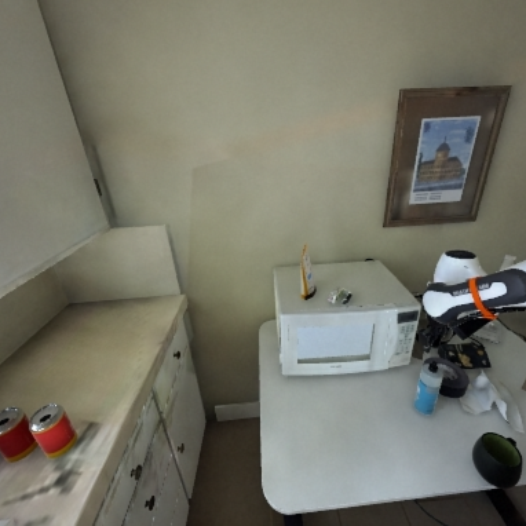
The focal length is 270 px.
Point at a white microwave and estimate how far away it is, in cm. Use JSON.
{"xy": [375, 313], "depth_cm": 96.0}
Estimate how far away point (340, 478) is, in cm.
75.9
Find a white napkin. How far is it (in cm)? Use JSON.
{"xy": [472, 397], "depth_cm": 96.8}
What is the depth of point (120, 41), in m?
0.913
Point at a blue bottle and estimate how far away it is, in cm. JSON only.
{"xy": [427, 379], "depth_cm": 86.0}
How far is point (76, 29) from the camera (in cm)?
89.0
